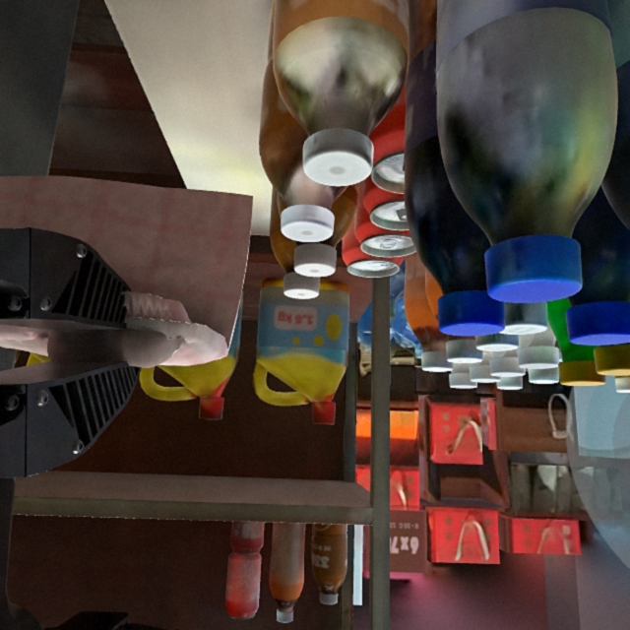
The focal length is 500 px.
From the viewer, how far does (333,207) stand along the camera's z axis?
0.359 metres

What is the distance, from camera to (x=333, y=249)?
369 mm

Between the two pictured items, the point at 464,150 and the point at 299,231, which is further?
the point at 299,231

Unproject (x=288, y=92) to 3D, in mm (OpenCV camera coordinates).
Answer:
(-12, -103, 232)

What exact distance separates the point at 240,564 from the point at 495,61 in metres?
1.005

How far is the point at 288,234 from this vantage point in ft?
1.019

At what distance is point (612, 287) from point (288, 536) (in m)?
0.838

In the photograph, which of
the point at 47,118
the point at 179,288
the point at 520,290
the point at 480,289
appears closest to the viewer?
the point at 520,290

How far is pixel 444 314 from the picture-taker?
235 mm

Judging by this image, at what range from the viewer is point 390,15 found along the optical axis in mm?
220

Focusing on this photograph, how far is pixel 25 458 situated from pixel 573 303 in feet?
0.782

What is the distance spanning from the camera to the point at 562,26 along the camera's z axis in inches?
6.43

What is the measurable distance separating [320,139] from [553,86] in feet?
0.311

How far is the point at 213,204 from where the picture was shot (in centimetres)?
20.5

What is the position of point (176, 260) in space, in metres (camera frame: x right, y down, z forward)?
(-0.055, -0.022, 0.200)

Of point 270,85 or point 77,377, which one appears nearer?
point 77,377

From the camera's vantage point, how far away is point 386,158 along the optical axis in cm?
31.3
